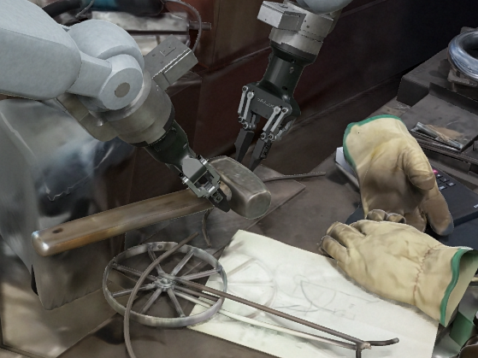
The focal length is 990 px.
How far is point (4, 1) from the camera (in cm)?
94.4
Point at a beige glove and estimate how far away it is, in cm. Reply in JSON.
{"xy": [398, 187], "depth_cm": 139.8}
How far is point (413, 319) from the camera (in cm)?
128.1
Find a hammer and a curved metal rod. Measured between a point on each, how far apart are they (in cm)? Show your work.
Hammer: at (89, 231), depth ~ 116.8 cm
Curved metal rod: at (126, 325), depth ~ 118.1 cm
Offset across the image ~ 12.1 cm
Depth offset = 118.1 - 116.8 = 1.3 cm
Distance = sqrt(offset across the image**2 + depth offset**2) = sqrt(12.1**2 + 1.3**2) = 12.2 cm
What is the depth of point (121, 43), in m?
1.029
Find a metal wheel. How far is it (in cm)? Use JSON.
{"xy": [167, 285], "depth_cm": 125.3}
